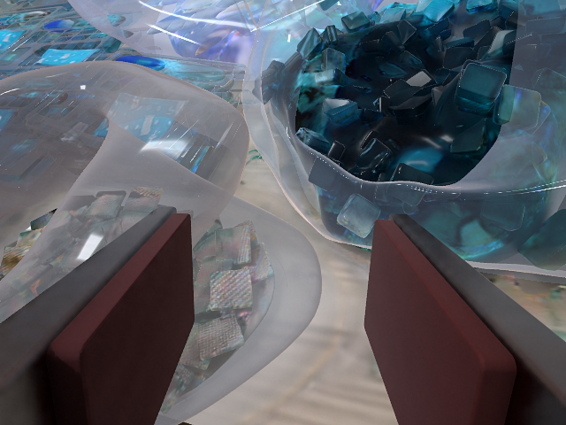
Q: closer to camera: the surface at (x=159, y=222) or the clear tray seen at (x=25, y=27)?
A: The surface at (x=159, y=222).
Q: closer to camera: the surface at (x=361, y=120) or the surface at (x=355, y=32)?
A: The surface at (x=361, y=120).
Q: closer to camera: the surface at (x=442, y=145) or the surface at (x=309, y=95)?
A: The surface at (x=442, y=145).
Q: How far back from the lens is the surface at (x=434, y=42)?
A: 0.264 m.
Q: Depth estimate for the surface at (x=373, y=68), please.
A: 0.248 m.
